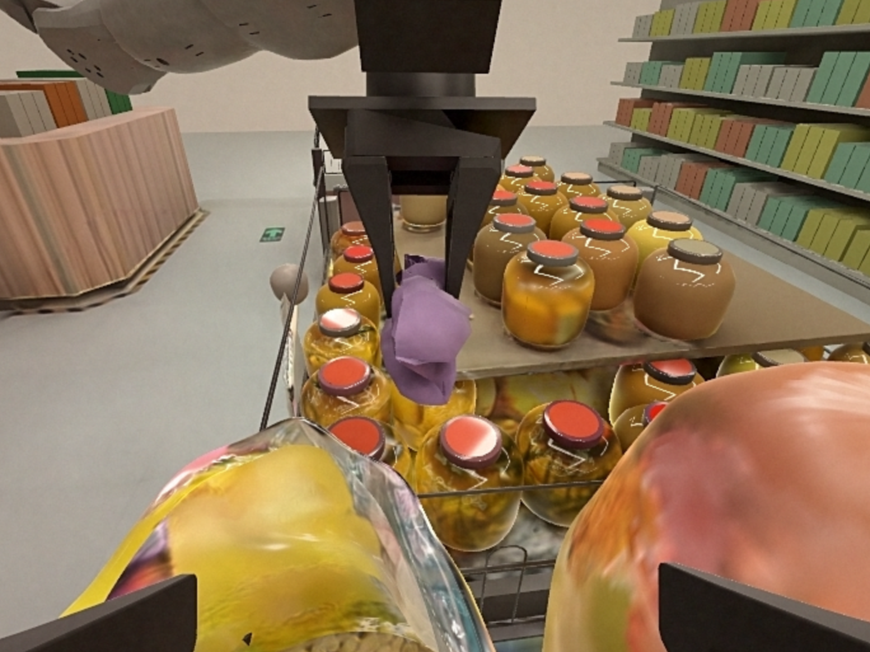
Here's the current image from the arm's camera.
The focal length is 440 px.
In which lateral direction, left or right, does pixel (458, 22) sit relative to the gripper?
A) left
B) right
B) right
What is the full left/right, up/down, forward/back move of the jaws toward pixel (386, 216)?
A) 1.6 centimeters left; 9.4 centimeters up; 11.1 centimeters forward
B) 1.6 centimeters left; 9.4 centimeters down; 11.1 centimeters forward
A) 1.6 centimeters left; 9.4 centimeters up; 11.1 centimeters forward
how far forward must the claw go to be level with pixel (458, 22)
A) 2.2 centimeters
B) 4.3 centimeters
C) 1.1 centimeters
B) 4.3 centimeters
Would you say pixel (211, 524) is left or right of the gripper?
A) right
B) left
B) left
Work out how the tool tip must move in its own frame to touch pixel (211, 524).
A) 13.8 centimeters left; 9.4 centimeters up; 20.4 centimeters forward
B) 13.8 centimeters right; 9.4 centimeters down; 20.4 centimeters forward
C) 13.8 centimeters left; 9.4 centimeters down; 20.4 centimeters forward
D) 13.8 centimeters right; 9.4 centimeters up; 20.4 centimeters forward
C) 13.8 centimeters left; 9.4 centimeters down; 20.4 centimeters forward
